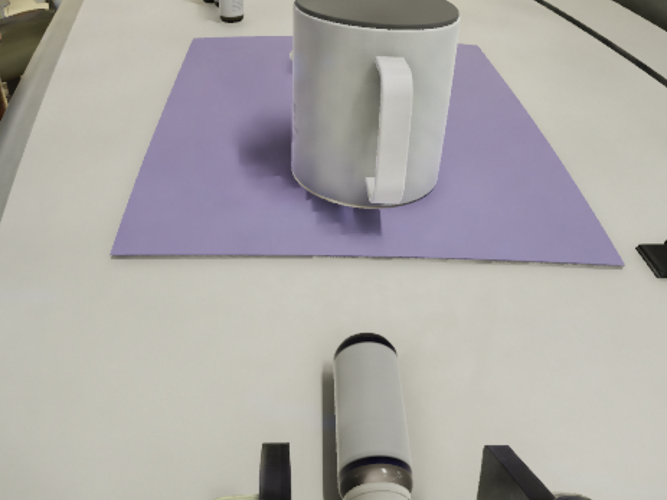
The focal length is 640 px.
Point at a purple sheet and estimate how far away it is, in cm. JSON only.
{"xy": [183, 185], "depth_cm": 34.2}
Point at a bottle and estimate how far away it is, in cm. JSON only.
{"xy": [363, 358], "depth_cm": 22.2}
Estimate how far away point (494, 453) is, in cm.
15.8
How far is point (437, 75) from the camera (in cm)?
27.9
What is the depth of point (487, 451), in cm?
16.3
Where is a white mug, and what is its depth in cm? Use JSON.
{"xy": [399, 39], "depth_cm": 25.9}
